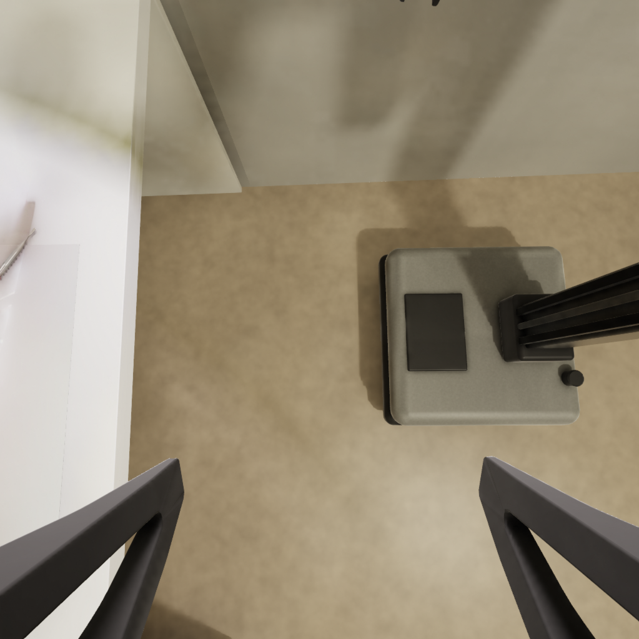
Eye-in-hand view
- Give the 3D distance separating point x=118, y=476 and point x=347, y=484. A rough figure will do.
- Approximately 81 cm.
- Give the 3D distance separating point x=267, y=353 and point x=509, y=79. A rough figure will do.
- Approximately 93 cm.
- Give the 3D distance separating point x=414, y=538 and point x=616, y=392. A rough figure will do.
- Approximately 75 cm.
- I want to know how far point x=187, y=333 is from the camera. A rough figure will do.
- Roughly 116 cm.
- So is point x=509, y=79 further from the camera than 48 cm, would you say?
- yes
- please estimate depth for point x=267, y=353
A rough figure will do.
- 115 cm.
